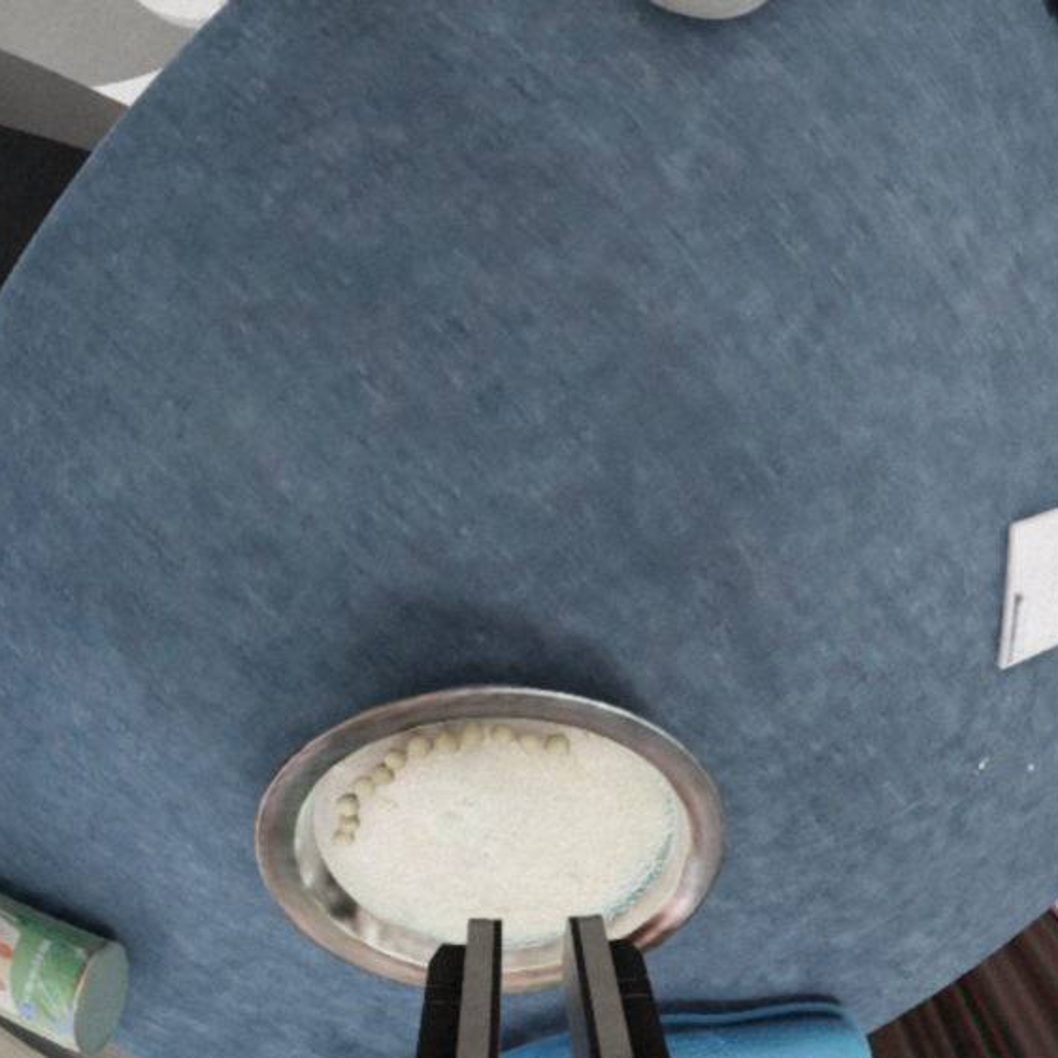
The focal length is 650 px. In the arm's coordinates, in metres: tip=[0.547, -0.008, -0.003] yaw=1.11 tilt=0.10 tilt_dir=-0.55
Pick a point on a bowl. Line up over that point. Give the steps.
Bowl: pixel (310, 777)
Where the gripper would land: (525, 766)
Error right in the image ≈ -0.056 m
Error up in the image ≈ 0.007 m
Image right, in the arm's axes = (cos(yaw), sin(yaw)) = (cos(1.11), sin(1.11)) = (0.445, 0.896)
Image up, in the arm's axes = (-sin(yaw), cos(yaw)) = (-0.896, 0.445)
Move = error right · image right + error up · image up = -0.056 · (0.445, 0.896) + 0.007 · (-0.896, 0.445) = (-0.031, -0.047) m
Goal = tip + move = (0.547, -0.008) + (-0.031, -0.047) = (0.516, -0.055) m
Length of the move = √((-0.031)² + (-0.047)²) = 0.056 m
Lined up already (within 0.02 m)? 0.056 ≥ 0.02, so no
